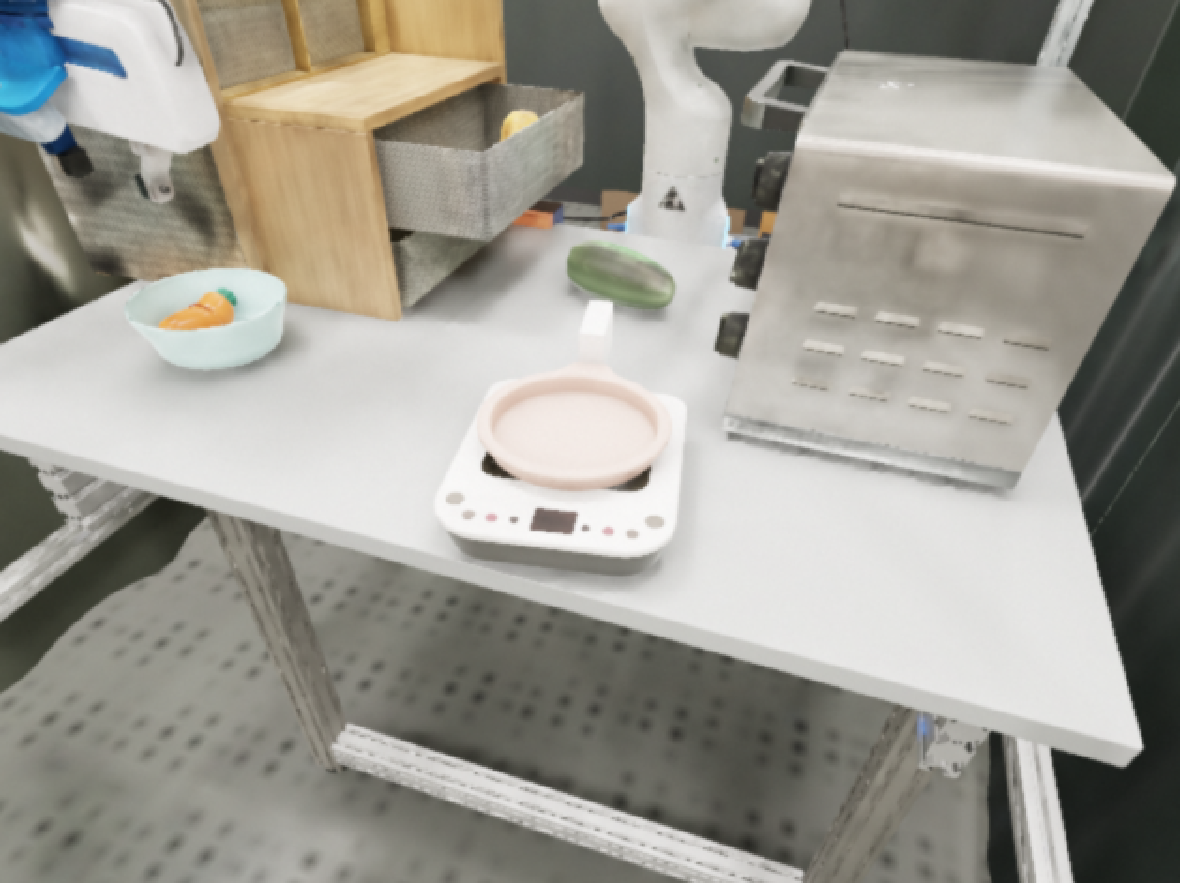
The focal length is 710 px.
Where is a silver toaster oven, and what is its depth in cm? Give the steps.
Pixel: (1012, 270)
Opposite edges: (774, 224), (1117, 295)
Size in pixels = sqrt((1117 - 774)**2 + (295 - 224)**2) = 350 px
Physical size ~ 20.4 cm
Depth = focal length * physical size / size in pixels = 710 * 20.4 / 350 = 41.4 cm
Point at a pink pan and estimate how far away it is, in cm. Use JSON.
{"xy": [529, 422], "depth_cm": 50.8}
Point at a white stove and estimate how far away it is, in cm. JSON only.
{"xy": [638, 535], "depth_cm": 42.6}
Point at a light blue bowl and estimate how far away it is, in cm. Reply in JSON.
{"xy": [259, 293], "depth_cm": 66.6}
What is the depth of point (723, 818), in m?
1.222
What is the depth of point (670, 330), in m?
0.706
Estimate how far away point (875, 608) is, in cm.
43.3
